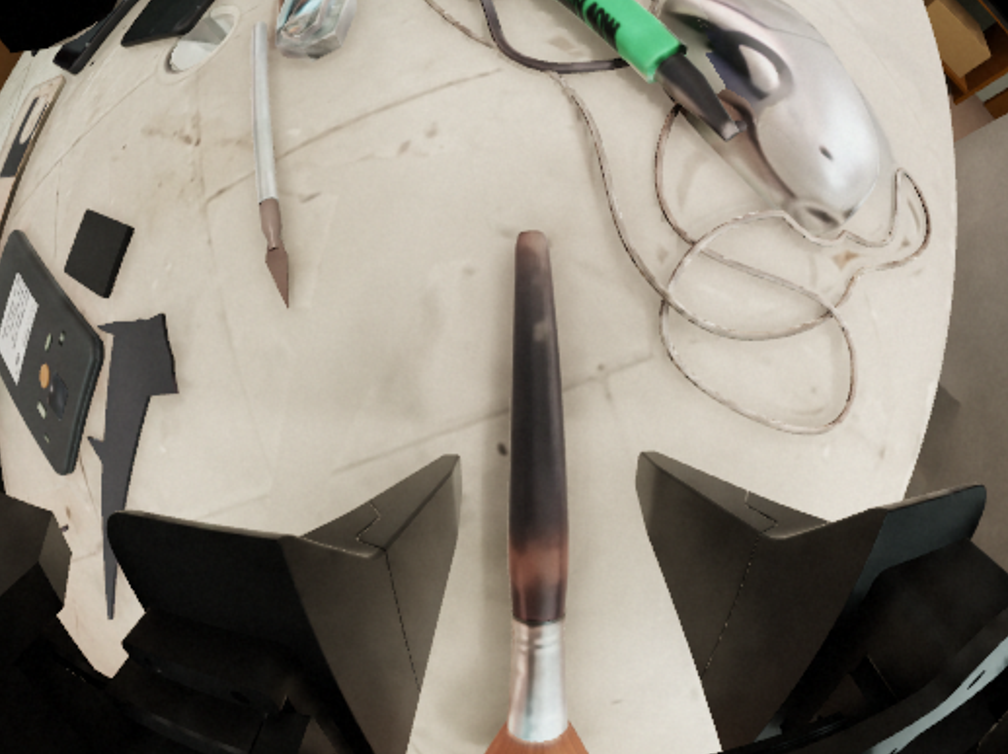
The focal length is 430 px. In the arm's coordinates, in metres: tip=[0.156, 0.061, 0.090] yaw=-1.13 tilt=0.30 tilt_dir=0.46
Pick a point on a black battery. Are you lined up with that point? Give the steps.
Black battery: pixel (98, 242)
Where the gripper would land: (548, 470)
Offset right in the image: about -0.197 m
Offset up in the image: about 0.092 m
Image right, in the arm's axes = (cos(yaw), sin(yaw)) = (cos(-1.13), sin(-1.13)) = (0.427, -0.904)
Image up, in the arm's axes = (-sin(yaw), cos(yaw)) = (0.904, 0.427)
Move = offset right * image right + offset up * image up = -0.197 * (0.427, -0.904) + 0.092 * (0.904, 0.427) = (-0.001, 0.217) m
New position = tip + move = (0.156, 0.061) + (-0.001, 0.217) = (0.155, 0.278) m
Distance to move = sqrt((-0.001)^2 + 0.217^2) = 0.217 m
Lined up (within 0.02 m)? 0.217 >= 0.02, so no
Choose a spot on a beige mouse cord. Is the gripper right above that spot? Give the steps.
Beige mouse cord: pixel (708, 252)
Where the gripper would land: (548, 470)
Offset right in the image: about 0.055 m
Offset up in the image: about 0.065 m
Image right, in the arm's axes = (cos(yaw), sin(yaw)) = (cos(-1.13), sin(-1.13)) = (0.427, -0.904)
Image up, in the arm's axes = (-sin(yaw), cos(yaw)) = (0.904, 0.427)
Move = offset right * image right + offset up * image up = 0.055 * (0.427, -0.904) + 0.065 * (0.904, 0.427) = (0.082, -0.022) m
New position = tip + move = (0.156, 0.061) + (0.082, -0.022) = (0.238, 0.039) m
Distance to move = sqrt(0.082^2 + (-0.022)^2) = 0.085 m
Lined up (within 0.02 m)? 0.085 >= 0.02, so no
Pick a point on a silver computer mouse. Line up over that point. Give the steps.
Silver computer mouse: pixel (784, 147)
Where the gripper would land: (548, 470)
Offset right in the image: about 0.080 m
Offset up in the image: about 0.098 m
Image right, in the arm's axes = (cos(yaw), sin(yaw)) = (cos(-1.13), sin(-1.13)) = (0.427, -0.904)
Image up, in the arm's axes = (-sin(yaw), cos(yaw)) = (0.904, 0.427)
Move = offset right * image right + offset up * image up = 0.080 * (0.427, -0.904) + 0.098 * (0.904, 0.427) = (0.123, -0.030) m
New position = tip + move = (0.156, 0.061) + (0.123, -0.030) = (0.279, 0.031) m
Distance to move = sqrt(0.123^2 + (-0.030)^2) = 0.127 m
Lined up already (within 0.02 m)? 0.127 >= 0.02, so no
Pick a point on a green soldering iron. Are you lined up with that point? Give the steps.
Green soldering iron: pixel (658, 43)
Where the gripper would land: (548, 470)
Offset right in the image: about 0.040 m
Offset up in the image: about 0.135 m
Image right, in the arm's axes = (cos(yaw), sin(yaw)) = (cos(-1.13), sin(-1.13)) = (0.427, -0.904)
Image up, in the arm's axes = (-sin(yaw), cos(yaw)) = (0.904, 0.427)
Move = offset right * image right + offset up * image up = 0.040 * (0.427, -0.904) + 0.135 * (0.904, 0.427) = (0.139, 0.021) m
New position = tip + move = (0.156, 0.061) + (0.139, 0.021) = (0.295, 0.082) m
Distance to move = sqrt(0.139^2 + 0.021^2) = 0.141 m
Lined up (within 0.02 m)? 0.141 >= 0.02, so no
